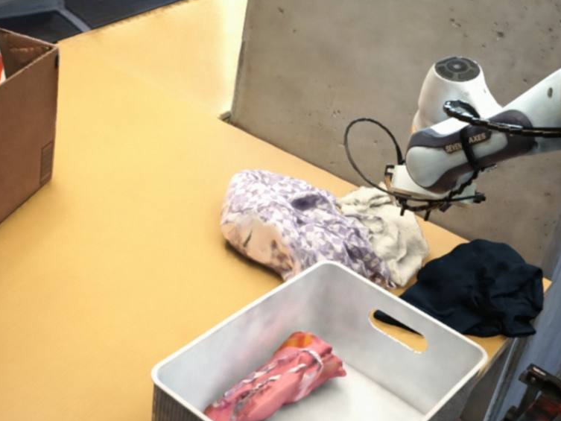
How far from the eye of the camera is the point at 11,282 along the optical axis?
5.000 ft

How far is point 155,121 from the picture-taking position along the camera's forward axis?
2.031 meters

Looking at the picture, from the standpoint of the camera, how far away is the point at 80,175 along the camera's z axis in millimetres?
1810

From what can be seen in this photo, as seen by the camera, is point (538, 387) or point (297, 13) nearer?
point (538, 387)

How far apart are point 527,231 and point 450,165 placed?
48.0 centimetres

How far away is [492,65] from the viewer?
5.500ft

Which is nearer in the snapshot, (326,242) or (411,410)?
(411,410)

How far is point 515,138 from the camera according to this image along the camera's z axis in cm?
123.5

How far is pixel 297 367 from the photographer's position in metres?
1.314

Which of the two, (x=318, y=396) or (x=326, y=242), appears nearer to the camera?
(x=318, y=396)

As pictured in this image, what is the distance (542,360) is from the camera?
90.13 inches

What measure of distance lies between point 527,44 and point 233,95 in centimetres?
67.9

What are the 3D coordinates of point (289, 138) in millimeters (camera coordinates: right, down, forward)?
(19, -150, 1996)

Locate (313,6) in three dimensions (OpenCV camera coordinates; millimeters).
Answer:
(63, -392, 1840)

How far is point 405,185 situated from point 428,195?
0.131ft

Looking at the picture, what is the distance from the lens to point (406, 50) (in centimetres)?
176.2

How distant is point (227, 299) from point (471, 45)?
0.620 m
